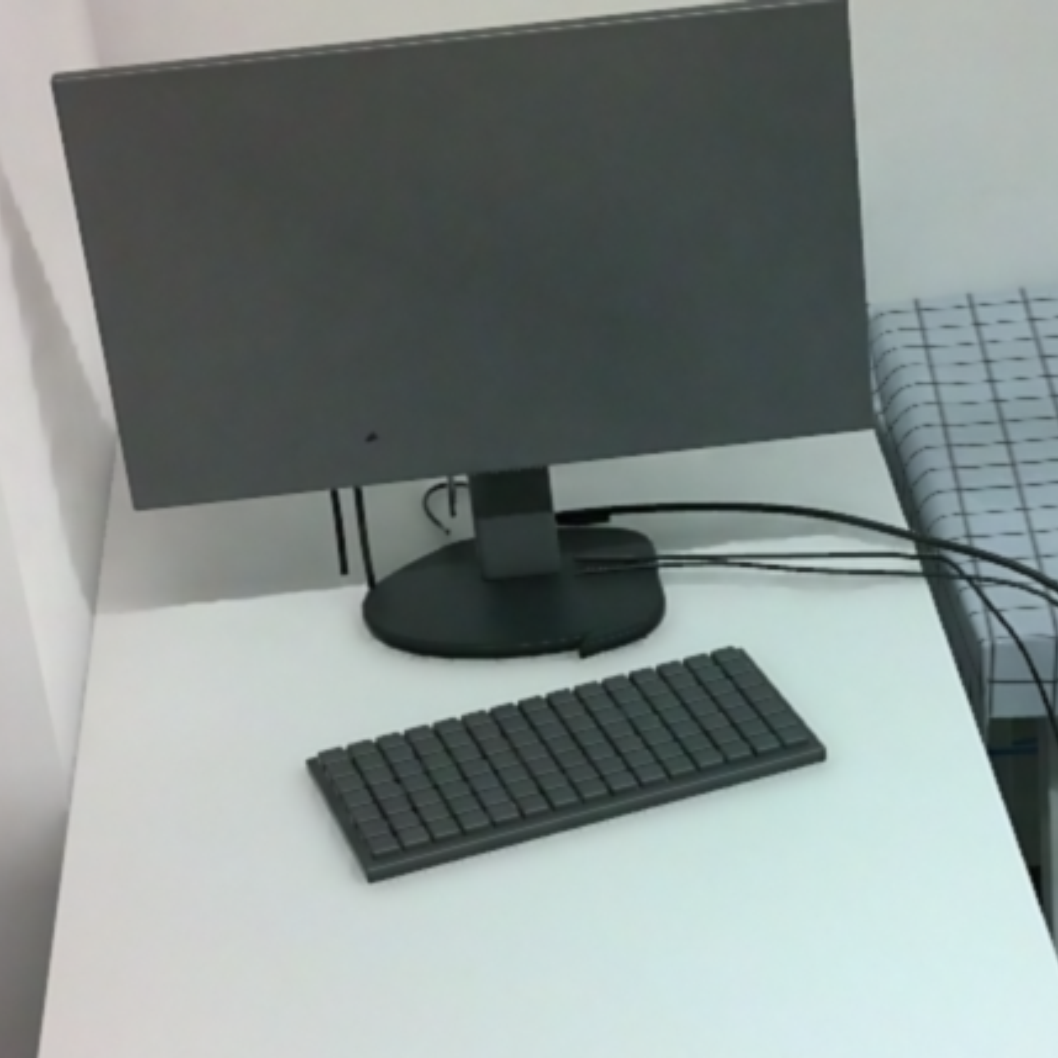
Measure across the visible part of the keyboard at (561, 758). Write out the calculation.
Actual size ≈ 29.7 cm
Edge pixels: (333, 820), (786, 698)
Apparent size = sqrt((786 - 333)^2 + (820 - 698)^2) = 469 px
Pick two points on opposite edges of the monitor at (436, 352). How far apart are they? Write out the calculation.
Actual size ≈ 49.3 cm
Edge pixels: (110, 387), (867, 307)
Apparent size = sqrt((867 - 110)^2 + (387 - 307)^2) = 761 px
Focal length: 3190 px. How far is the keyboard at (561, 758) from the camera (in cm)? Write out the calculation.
Distance from the camera = focal length * actual size / apparent size = 3190 * 29.7 / 469 = 202.0 cm
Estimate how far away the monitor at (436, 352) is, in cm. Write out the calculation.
Distance from the camera = focal length * actual size / apparent size = 3190 * 49.3 / 761 = 206.7 cm
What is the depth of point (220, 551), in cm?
229.2
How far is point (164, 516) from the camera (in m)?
2.35
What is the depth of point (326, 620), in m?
2.19
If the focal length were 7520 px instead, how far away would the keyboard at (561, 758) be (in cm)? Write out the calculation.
Distance from the camera = focal length * actual size / apparent size = 7520 * 29.7 / 469 = 476.2 cm
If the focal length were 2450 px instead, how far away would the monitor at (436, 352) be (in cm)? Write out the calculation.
Distance from the camera = focal length * actual size / apparent size = 2450 * 49.3 / 761 = 158.7 cm
